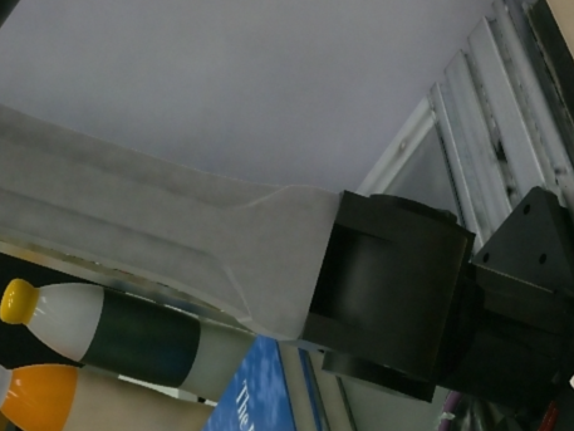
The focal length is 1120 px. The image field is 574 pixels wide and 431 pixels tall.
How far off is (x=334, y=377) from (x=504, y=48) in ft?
0.829

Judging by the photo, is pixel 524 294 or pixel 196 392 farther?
pixel 196 392

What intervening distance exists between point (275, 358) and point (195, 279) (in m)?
0.316

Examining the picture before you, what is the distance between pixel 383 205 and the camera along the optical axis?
18.78 inches

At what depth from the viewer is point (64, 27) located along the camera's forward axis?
29.95 inches

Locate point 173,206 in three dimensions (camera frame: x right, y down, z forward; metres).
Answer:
(-0.046, -0.004, 0.463)

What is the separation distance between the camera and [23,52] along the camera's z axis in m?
0.772

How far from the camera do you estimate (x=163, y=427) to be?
0.867 metres

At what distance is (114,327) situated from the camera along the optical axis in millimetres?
854

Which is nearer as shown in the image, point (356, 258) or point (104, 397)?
point (356, 258)

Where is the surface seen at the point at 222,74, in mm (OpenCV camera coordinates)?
(-45, -99, 792)

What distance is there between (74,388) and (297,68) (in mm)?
292

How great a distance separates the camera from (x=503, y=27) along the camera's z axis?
0.740m

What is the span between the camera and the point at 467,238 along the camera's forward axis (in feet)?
1.715

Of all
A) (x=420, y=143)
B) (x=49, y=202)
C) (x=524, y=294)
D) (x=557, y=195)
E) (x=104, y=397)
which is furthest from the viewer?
(x=104, y=397)

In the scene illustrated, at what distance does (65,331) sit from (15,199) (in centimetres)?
40.8

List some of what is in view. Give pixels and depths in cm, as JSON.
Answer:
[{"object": "bottle", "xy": [55, 406], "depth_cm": 83.8}]

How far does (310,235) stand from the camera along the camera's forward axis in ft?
1.551
